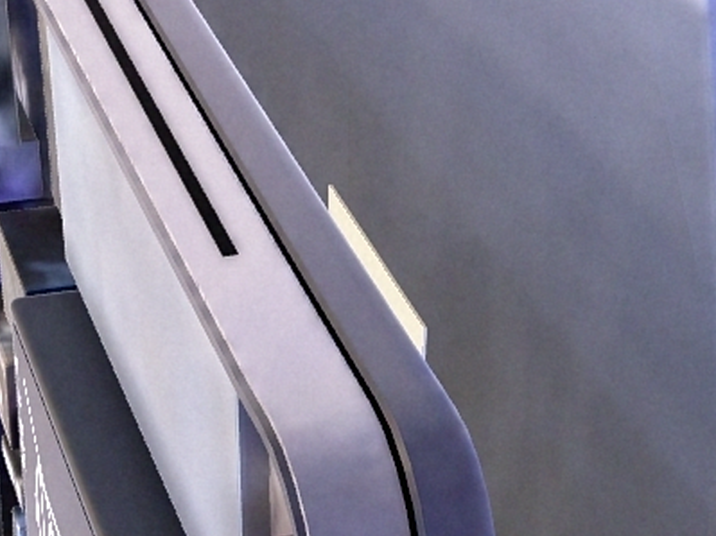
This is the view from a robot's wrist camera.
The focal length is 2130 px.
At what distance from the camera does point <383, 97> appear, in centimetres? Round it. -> Estimated at 23 centimetres.
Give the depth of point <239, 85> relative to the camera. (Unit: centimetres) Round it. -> I'd estimate 14 centimetres.
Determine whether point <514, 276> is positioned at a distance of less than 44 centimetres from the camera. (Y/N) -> Y
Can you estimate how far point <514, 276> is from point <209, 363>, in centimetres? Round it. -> They're about 9 centimetres apart.
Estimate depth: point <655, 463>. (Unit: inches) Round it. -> About 8 inches from the camera.
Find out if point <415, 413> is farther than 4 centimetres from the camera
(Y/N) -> Y
